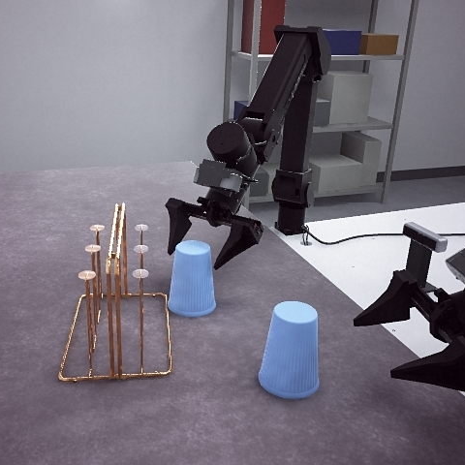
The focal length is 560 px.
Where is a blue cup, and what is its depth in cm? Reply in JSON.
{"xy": [294, 323], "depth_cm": 67.6}
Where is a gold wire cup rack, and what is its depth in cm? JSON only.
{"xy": [121, 226], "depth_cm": 77.6}
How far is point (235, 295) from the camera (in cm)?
95.1
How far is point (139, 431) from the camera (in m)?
0.645
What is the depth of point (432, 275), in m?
1.057
